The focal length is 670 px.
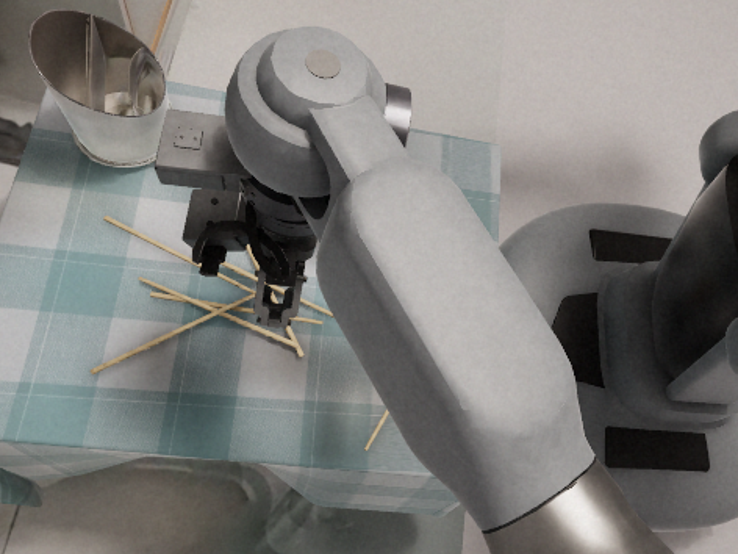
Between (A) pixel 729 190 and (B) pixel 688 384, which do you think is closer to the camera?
(A) pixel 729 190

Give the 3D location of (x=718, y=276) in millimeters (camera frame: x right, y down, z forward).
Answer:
(346, 0, 632)

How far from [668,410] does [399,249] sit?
80.1cm

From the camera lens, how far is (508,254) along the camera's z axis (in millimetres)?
1111

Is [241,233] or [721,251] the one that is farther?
[721,251]

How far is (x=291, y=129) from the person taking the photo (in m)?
0.359

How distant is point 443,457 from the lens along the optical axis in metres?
0.335

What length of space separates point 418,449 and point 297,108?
0.625ft

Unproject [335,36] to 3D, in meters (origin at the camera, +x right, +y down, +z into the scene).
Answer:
(-0.018, -0.133, 0.368)

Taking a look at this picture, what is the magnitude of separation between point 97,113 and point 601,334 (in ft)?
2.561

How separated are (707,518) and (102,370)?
0.902 m

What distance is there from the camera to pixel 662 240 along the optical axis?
1.133m

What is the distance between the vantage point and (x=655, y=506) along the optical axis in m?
1.003

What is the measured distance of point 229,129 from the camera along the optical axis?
384mm

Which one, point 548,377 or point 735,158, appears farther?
point 735,158

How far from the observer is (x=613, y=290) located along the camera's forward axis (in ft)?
3.438

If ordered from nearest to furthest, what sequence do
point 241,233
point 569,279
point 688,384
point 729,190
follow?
point 241,233
point 729,190
point 688,384
point 569,279

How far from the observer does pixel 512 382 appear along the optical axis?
311mm

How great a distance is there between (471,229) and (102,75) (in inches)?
23.55

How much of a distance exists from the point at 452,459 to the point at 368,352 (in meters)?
0.073

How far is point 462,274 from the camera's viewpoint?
12.86 inches

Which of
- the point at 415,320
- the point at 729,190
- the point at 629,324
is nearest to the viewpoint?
the point at 415,320

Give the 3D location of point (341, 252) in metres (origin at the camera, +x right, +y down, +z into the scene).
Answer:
(-0.013, -0.013, 0.340)
